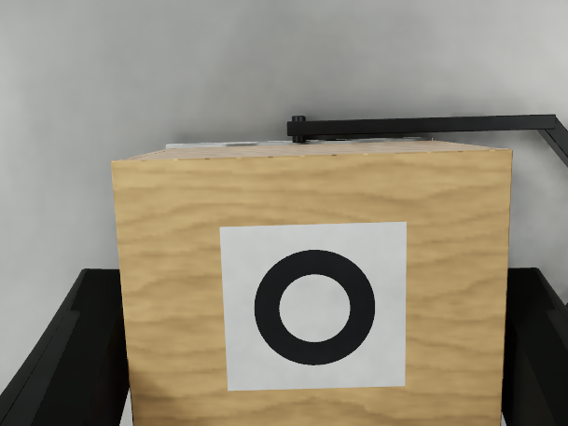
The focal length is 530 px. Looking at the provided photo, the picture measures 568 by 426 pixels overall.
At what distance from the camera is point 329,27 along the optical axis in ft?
0.486

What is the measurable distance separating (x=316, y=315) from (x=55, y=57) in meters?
0.106

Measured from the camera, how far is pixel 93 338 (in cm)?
10.7

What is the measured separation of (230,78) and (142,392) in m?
0.088

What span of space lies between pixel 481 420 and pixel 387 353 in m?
0.025

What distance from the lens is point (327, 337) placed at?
4.14 inches

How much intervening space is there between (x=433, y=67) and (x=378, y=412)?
0.095 m

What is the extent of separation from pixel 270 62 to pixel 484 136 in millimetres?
66

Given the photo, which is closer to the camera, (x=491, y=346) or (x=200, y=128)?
(x=491, y=346)

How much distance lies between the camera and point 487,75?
0.150 metres

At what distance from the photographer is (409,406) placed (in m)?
0.108

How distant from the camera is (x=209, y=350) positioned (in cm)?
10.6

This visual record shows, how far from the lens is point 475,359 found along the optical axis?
0.348 ft

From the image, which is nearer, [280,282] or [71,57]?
[280,282]

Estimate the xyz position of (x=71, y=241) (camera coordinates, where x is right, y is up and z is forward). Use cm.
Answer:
(-6.4, -0.9, 15.9)

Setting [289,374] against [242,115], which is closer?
[289,374]

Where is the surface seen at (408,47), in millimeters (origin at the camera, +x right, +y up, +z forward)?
(35, 47, 149)

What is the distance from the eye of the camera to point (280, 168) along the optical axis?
0.099m

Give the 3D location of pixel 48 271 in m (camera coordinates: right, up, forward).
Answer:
(-0.072, -0.018, 0.160)

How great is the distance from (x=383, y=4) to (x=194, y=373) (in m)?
0.110

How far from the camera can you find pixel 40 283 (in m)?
0.161
